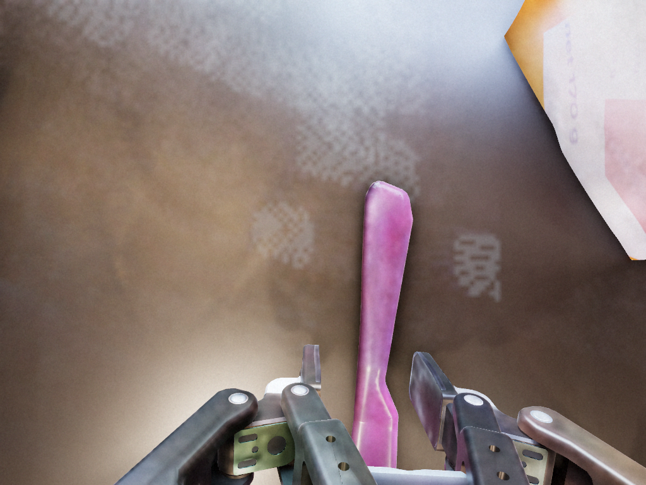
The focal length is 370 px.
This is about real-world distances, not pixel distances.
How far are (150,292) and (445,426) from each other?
0.139 m

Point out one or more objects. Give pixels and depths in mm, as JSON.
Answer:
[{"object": "purple plastic knife", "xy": [392, 239], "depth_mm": 173}]

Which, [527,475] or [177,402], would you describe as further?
[177,402]

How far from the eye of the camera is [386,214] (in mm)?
175

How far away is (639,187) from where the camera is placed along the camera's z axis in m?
0.158

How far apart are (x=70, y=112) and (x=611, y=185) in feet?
0.844

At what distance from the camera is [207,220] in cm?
18.0

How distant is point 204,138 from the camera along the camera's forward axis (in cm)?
18.1

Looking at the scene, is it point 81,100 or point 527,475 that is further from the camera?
point 81,100

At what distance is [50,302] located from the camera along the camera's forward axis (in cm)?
17.6

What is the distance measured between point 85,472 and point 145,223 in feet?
0.388

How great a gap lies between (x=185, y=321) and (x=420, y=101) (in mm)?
157

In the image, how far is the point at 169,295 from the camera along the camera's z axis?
6.99 inches

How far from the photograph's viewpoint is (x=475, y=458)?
8.9 centimetres

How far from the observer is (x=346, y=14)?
186 mm

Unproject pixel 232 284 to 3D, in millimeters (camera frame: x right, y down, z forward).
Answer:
(-43, 20, 179)

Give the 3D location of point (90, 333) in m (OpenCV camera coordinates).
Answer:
(-0.110, 0.043, 0.176)
